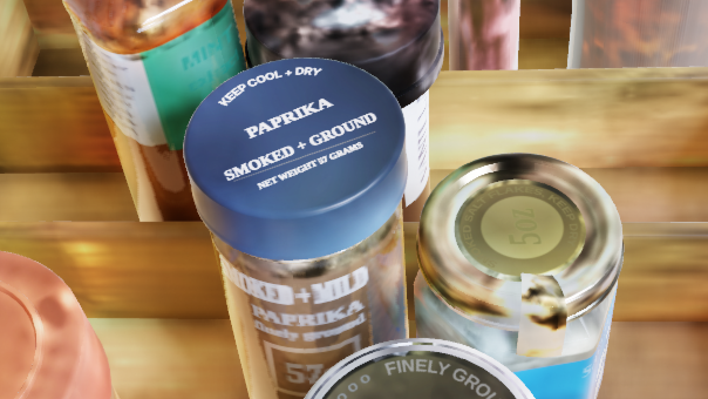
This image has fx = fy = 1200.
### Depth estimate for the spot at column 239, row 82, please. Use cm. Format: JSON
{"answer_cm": 27.8}

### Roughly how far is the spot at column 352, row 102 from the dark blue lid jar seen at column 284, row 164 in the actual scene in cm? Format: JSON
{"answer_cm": 2.3}

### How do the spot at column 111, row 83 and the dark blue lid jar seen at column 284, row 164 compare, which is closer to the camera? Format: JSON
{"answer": "dark blue lid jar seen at column 284, row 164"}

